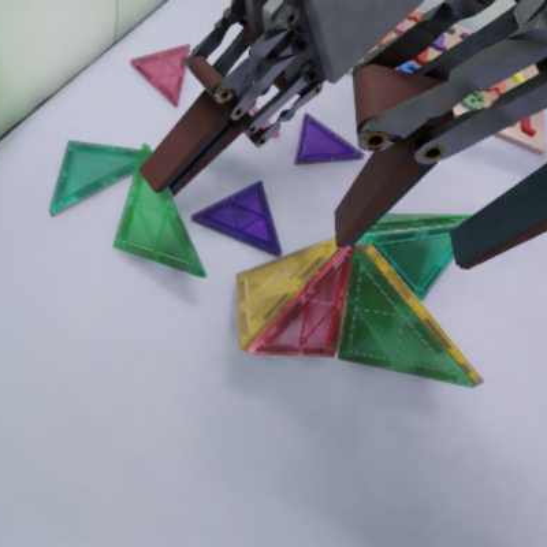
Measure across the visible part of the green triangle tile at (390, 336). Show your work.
Physical span ≈ 4.4 cm
Opposite edges: (359, 363), (417, 314)
Span in pixels = √((417 − 359)² + (363 − 314)²) = 76 px
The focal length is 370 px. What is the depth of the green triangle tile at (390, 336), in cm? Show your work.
Depth = focal length × physical span / span in pixels = 370 × 4.4 / 76 = 21.4 cm
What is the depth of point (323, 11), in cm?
17.7
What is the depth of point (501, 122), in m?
0.099
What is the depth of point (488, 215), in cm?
16.5
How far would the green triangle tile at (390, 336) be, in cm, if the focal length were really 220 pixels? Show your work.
Depth = focal length × physical span / span in pixels = 220 × 4.4 / 76 = 12.7 cm
